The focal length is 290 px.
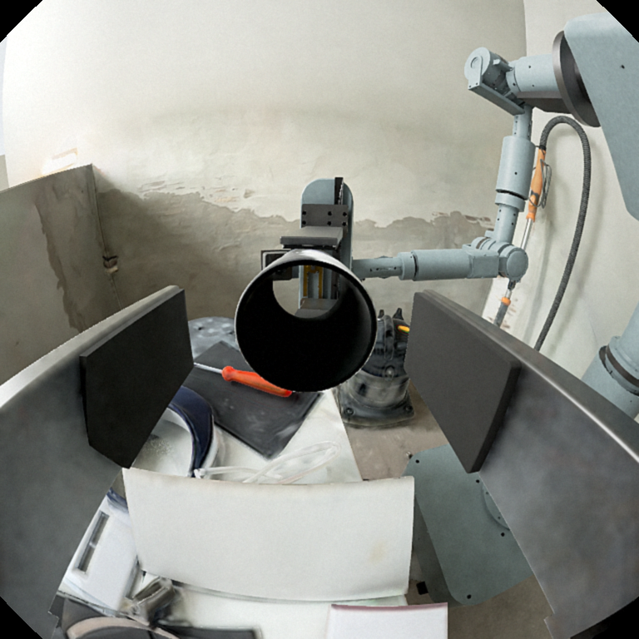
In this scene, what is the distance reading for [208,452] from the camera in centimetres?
30.0

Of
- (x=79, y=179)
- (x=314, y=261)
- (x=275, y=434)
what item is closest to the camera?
(x=314, y=261)

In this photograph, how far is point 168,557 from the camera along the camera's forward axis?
0.184 m

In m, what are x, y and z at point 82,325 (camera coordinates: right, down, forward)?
(-0.981, 0.026, 0.929)

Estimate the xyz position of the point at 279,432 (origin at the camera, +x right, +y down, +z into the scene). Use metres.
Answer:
(-0.052, 0.148, 0.361)

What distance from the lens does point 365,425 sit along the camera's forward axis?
4.037 ft

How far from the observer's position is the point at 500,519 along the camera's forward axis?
55.0cm

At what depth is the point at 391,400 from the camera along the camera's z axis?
1.207 m

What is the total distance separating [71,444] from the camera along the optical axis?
3.4 centimetres

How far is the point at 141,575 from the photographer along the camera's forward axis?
17.7 cm

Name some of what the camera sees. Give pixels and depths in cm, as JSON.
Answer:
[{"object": "black tube", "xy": [334, 340], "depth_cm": 13.9}, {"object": "white board", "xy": [210, 543], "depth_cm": 19.3}, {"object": "clear safety glasses", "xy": [333, 446], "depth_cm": 31.9}, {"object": "grey ribbed hose", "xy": [578, 232], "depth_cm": 90.5}, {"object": "long reach wall sander", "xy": [533, 199], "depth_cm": 109.2}]

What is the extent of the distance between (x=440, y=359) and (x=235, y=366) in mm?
426

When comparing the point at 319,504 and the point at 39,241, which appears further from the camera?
the point at 39,241

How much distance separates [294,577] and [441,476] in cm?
67.0

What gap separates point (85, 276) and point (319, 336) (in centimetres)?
130.9

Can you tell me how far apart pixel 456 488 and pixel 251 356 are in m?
0.833

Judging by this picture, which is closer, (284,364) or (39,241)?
(284,364)

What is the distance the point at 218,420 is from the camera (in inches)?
14.53
